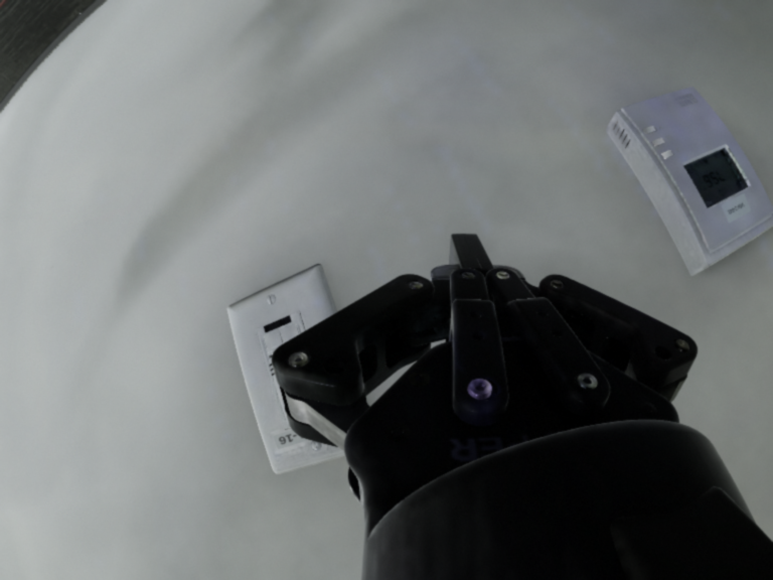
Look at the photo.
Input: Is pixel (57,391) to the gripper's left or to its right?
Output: Looks like left.
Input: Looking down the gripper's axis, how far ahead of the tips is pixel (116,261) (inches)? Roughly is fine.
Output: 4 inches or so.
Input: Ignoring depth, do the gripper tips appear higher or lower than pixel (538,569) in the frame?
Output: The gripper tips are higher in the frame.
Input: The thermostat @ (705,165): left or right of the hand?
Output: The thermostat @ (705,165)? right.
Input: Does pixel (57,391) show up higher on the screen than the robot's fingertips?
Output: No.
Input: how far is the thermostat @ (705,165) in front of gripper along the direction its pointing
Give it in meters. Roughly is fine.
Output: Estimated 0.04 meters.
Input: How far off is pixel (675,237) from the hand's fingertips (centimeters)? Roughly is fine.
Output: I'd put it at 15 centimeters.
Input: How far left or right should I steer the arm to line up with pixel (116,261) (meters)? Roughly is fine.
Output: I'd say 0.29 meters left.
